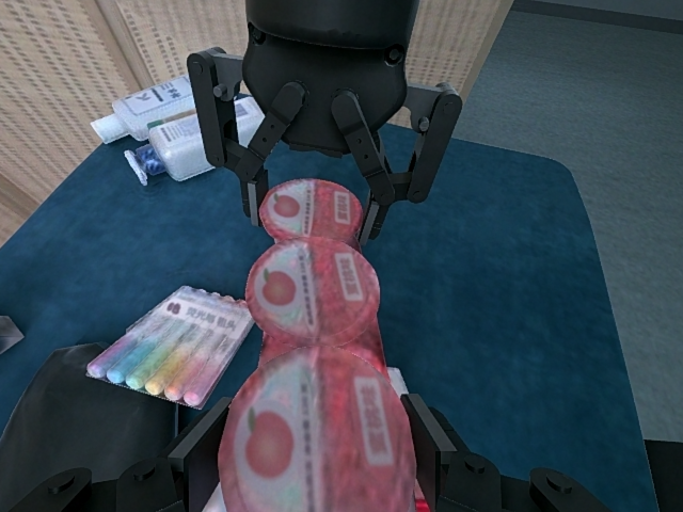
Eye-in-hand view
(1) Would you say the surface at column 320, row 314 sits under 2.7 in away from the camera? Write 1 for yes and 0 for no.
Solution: 0
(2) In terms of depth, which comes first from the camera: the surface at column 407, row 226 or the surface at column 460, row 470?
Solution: surface at column 460, row 470
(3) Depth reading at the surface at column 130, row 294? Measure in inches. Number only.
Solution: 11.5
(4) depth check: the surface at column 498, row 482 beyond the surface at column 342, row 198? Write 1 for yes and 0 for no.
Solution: 0
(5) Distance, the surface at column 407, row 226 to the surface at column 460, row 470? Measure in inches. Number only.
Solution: 12.3
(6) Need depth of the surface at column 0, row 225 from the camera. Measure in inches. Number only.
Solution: 29.8
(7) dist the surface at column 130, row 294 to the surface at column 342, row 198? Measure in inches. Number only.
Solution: 10.3
